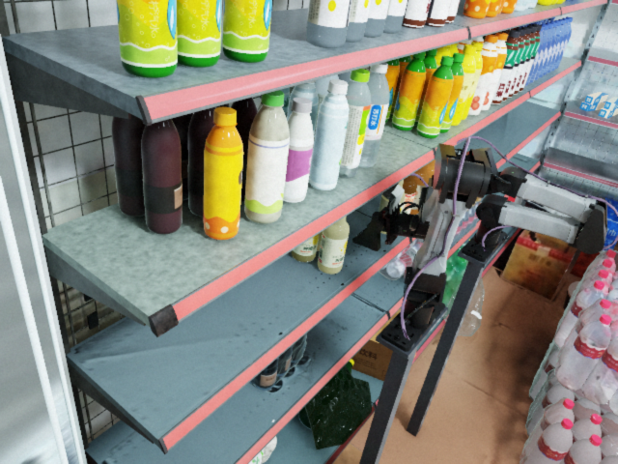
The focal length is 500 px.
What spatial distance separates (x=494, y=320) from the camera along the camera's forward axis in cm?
257.7

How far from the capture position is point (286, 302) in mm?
1153

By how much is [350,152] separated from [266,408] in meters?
0.68

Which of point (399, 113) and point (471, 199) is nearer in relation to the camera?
point (471, 199)

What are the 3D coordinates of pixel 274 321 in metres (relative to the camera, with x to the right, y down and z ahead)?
(-0.075, 0.196, 1.094)

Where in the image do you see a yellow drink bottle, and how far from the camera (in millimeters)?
(225, 226), 828 millimeters

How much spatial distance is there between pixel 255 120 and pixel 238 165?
9.1cm

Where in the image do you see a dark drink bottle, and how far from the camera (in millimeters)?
(165,154), 757 millimeters

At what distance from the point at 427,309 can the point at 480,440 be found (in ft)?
3.81

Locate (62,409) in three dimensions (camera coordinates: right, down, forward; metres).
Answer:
(-0.287, 0.206, 0.579)

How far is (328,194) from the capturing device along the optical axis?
1.03 meters

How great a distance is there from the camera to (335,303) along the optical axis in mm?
1189

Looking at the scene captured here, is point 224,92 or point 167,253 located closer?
point 224,92

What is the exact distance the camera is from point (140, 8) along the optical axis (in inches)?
20.47

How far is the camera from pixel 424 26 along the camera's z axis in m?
1.09

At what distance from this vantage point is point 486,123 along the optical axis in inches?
62.88

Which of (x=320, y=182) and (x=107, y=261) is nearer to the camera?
(x=107, y=261)

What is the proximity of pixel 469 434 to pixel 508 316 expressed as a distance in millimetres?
844

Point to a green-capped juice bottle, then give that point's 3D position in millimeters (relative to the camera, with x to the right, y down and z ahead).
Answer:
[405,106], at (262, -341, 1359)

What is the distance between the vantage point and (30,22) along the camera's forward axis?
2.419ft
